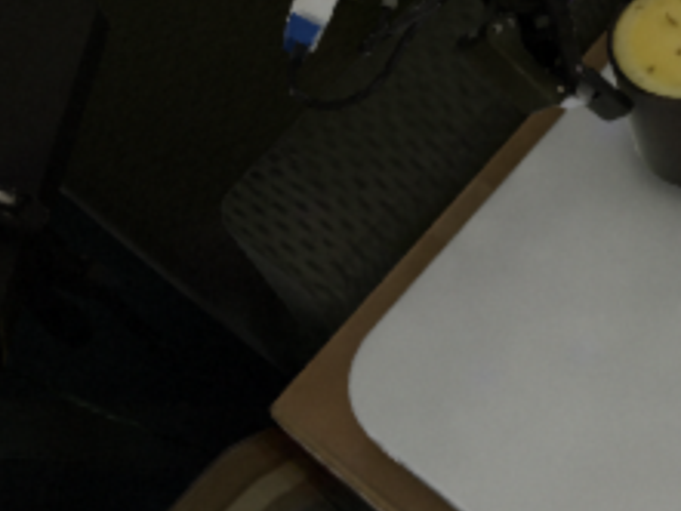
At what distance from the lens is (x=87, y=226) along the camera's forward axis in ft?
5.958

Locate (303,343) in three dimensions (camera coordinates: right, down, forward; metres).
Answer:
(-0.030, 0.072, 1.179)

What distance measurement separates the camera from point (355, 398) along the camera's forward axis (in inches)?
32.25

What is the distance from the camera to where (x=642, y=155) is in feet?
2.674

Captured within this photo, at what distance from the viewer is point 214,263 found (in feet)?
3.926

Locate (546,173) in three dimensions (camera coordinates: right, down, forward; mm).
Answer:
(125, -49, 850)

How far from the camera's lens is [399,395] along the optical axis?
2.663 ft

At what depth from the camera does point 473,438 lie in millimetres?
786

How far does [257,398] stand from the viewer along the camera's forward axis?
5.334 ft

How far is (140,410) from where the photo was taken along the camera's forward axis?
153.3 centimetres
